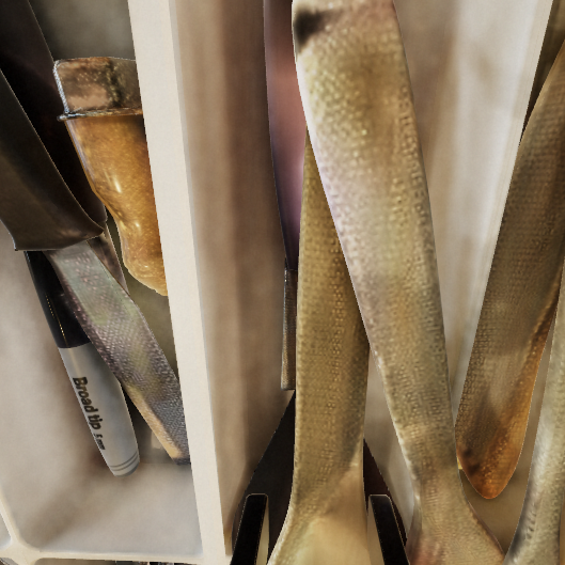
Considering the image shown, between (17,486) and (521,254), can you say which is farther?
(17,486)

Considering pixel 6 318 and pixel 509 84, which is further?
pixel 6 318

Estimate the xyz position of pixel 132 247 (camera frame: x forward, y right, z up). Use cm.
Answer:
(12.1, -5.4, 1.4)

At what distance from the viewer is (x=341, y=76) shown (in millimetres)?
75

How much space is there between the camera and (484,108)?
0.09m

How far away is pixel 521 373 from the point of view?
0.472 ft

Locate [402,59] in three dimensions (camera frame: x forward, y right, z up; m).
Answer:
(0.073, 0.030, 0.056)

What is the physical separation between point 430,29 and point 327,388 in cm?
13.7

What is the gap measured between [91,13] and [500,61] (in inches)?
5.63

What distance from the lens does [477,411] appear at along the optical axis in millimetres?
154

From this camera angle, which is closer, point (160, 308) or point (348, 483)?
point (348, 483)

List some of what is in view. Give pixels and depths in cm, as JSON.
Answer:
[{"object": "wooden fork", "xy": [391, 249], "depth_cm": 8.9}]

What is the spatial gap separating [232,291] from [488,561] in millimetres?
162

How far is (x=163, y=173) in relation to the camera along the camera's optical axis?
94 mm

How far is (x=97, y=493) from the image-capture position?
18.9 cm

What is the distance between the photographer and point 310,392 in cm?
11.5

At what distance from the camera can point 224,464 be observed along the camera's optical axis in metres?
0.15

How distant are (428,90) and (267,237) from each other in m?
0.09
